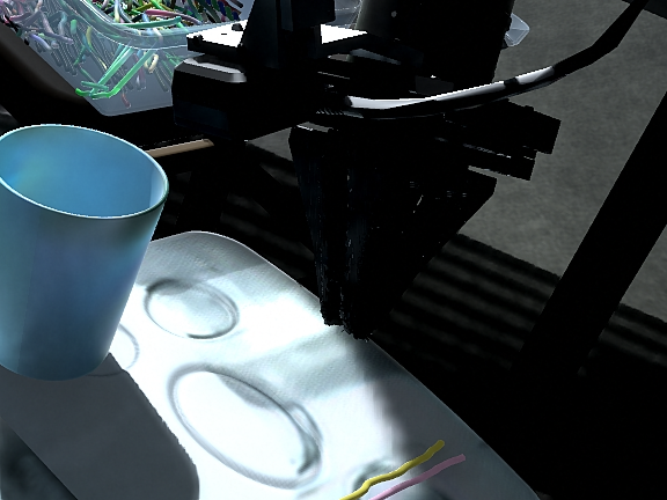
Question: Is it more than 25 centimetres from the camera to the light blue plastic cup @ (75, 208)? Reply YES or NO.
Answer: YES

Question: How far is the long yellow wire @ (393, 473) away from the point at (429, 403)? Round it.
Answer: 6 centimetres

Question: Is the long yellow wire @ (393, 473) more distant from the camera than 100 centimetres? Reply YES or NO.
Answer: NO

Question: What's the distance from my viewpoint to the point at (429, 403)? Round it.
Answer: 60 centimetres

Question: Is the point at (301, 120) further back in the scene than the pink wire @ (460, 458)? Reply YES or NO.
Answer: NO

